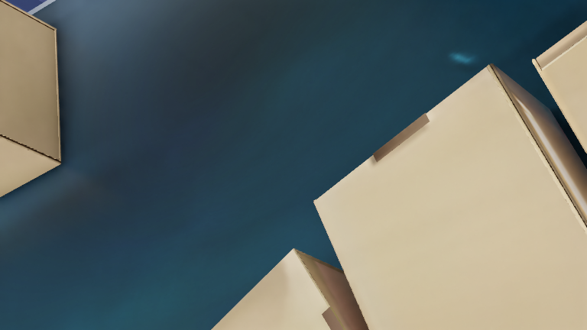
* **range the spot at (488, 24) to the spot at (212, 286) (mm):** 211
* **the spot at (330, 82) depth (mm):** 692
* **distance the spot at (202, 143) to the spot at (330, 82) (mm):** 95
